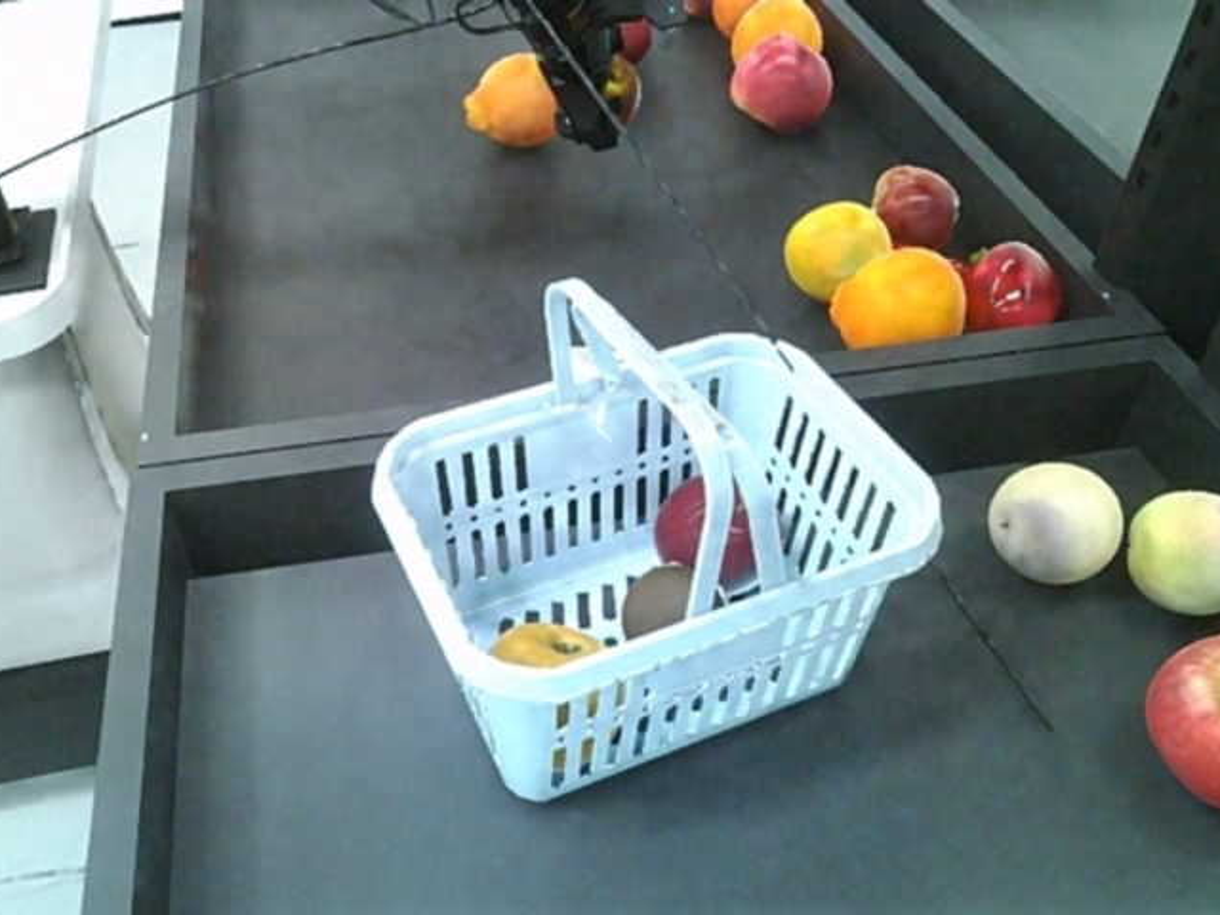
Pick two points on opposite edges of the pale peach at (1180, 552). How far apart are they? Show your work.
Actual size ≈ 7.6 cm
Edge pixels: (1180, 491), (1180, 613)
Size in the image = 613 − 491 = 122 px
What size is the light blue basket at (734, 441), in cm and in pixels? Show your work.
Actual size ≈ 27.5 cm
Edge pixels: (554, 284), (758, 716)
Size in the image = √((758 − 554)² + (716 − 284)²) = 478 px
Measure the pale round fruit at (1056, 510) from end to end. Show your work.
Actual size ≈ 7.6 cm
Edge pixels: (1056, 463), (1056, 582)
Size in the image = 582 − 463 = 119 px
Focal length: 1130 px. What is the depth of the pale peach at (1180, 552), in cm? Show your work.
Distance from the camera = focal length × actual size / size in the image = 1130 × 7.6 / 122 = 70.4 cm
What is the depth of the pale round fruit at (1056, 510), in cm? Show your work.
Distance from the camera = focal length × actual size / size in the image = 1130 × 7.6 / 119 = 72.2 cm
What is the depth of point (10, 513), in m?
1.185
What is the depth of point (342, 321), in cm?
98.6
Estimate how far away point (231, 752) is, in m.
0.680
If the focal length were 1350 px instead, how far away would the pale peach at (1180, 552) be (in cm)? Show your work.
Distance from the camera = focal length × actual size / size in the image = 1350 × 7.6 / 122 = 84.1 cm
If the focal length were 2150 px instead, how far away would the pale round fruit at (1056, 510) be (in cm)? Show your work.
Distance from the camera = focal length × actual size / size in the image = 2150 × 7.6 / 119 = 137.3 cm
